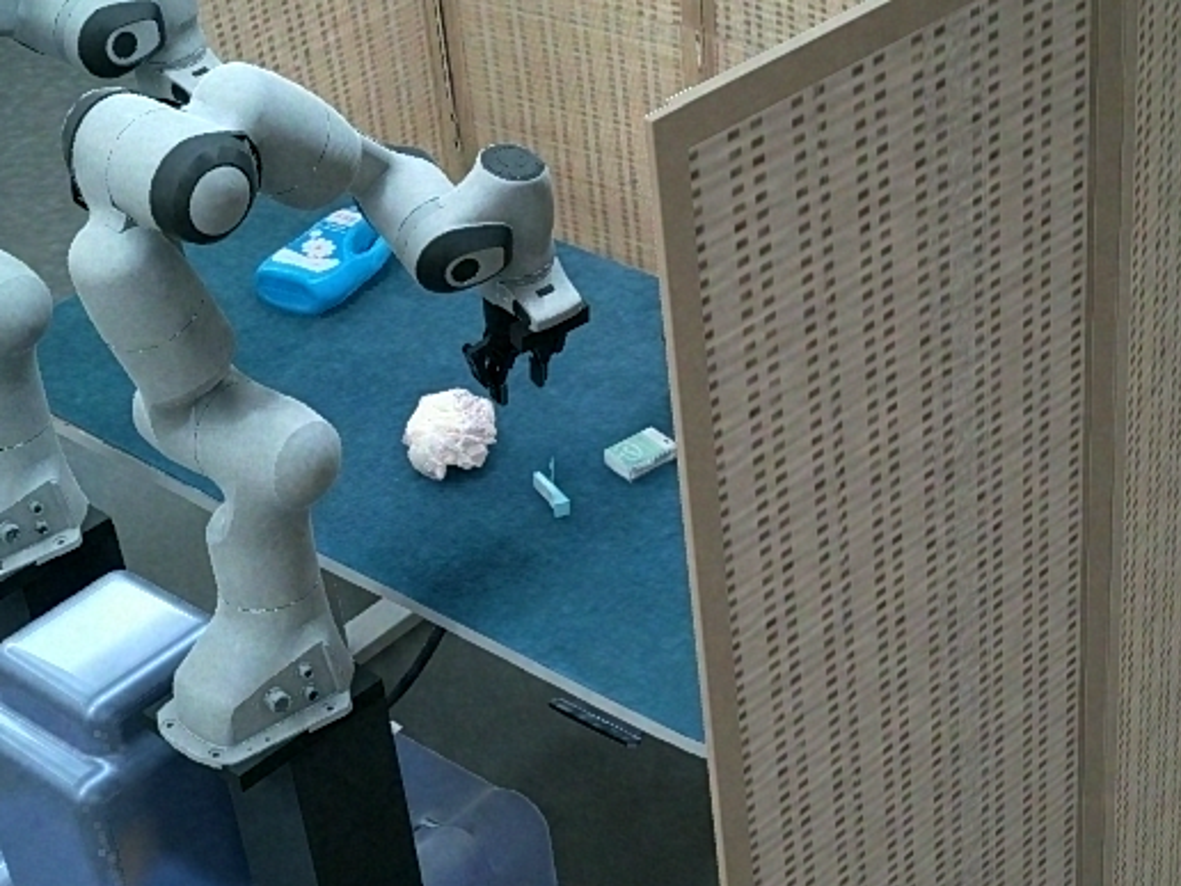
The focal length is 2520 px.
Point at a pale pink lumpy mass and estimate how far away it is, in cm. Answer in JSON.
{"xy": [440, 422], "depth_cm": 308.7}
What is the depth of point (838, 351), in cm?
193.3
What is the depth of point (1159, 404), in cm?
239.4
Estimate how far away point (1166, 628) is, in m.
2.62
